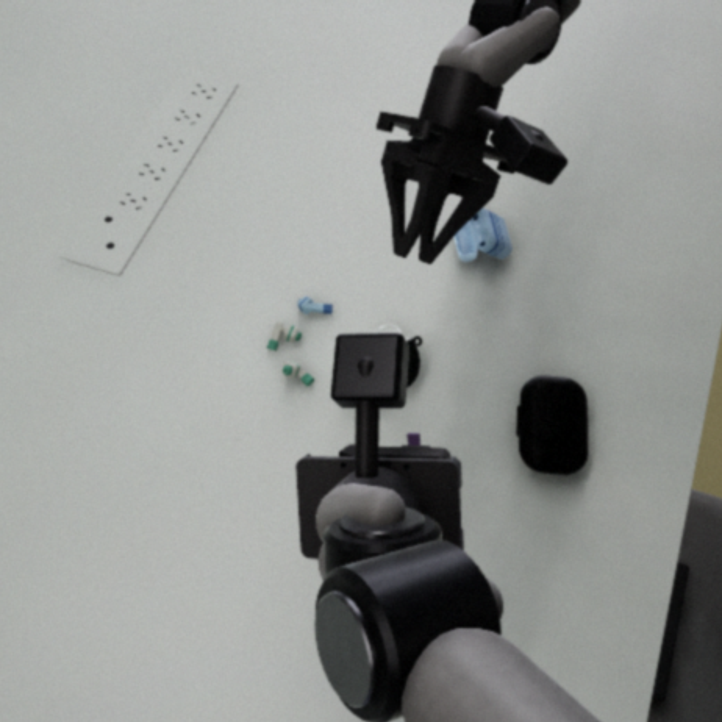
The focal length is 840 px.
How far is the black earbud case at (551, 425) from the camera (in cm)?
70.4
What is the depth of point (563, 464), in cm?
70.2
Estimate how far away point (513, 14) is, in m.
0.63
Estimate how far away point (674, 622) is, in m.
1.19
